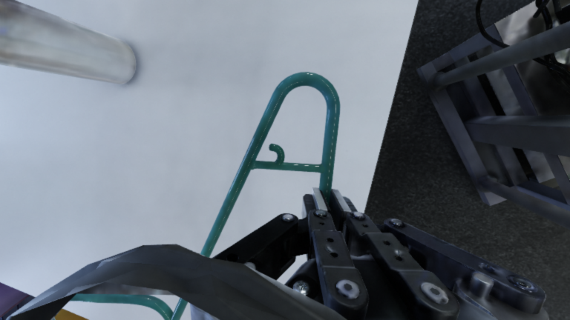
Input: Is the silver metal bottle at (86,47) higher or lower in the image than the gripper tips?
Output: Higher.
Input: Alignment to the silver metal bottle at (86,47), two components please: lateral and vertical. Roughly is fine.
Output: Left by 28 centimeters and up by 14 centimeters.
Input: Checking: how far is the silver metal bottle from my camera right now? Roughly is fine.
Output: 28 centimeters.
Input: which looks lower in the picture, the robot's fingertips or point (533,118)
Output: The robot's fingertips.
